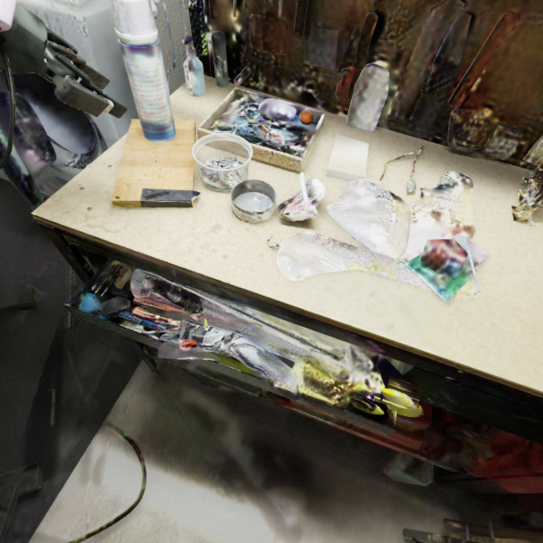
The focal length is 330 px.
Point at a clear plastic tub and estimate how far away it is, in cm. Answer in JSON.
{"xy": [236, 149], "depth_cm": 69.4}
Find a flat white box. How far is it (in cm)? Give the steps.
Pixel: (353, 159)
Edges: (330, 154), (366, 163)
Apparent size = √((366 − 330)² + (163 − 154)²) = 37 px
Physical size ≈ 8.6 cm
Distance = focal length × physical size / apparent size = 330 × 8.6 / 37 = 76.7 cm
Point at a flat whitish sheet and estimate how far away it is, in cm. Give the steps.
Pixel: (304, 248)
Edges: (277, 254), (405, 264)
Apparent size = √((405 − 277)² + (264 − 254)²) = 128 px
Physical size ≈ 23.8 cm
Distance = focal length × physical size / apparent size = 330 × 23.8 / 128 = 61.4 cm
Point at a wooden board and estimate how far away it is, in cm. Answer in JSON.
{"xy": [140, 185], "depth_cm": 61.6}
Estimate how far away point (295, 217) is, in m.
0.613
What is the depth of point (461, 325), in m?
0.548
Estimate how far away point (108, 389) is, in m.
1.218
